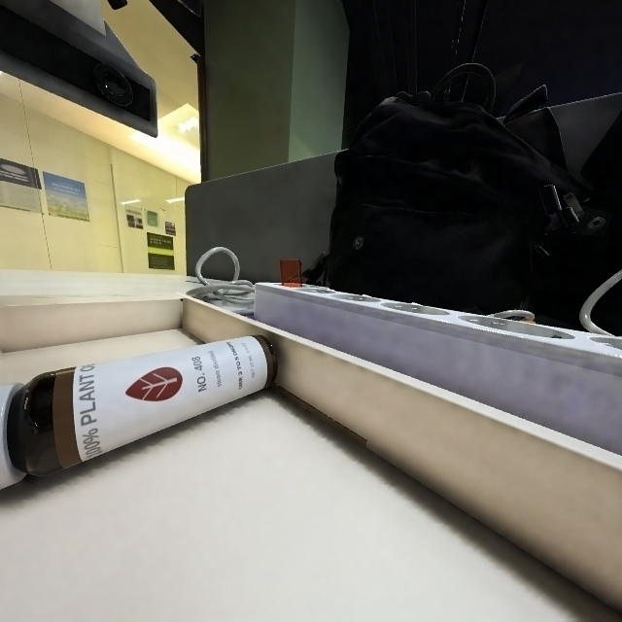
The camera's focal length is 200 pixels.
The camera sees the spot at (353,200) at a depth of 0.363 metres.
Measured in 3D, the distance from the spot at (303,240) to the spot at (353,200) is 0.292 metres.
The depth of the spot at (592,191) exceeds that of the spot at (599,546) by 0.310 metres.
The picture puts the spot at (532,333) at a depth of 0.097 metres.
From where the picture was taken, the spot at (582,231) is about 0.270 metres away.
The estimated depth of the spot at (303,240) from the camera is 0.636 metres.
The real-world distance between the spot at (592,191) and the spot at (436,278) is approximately 0.362 metres.
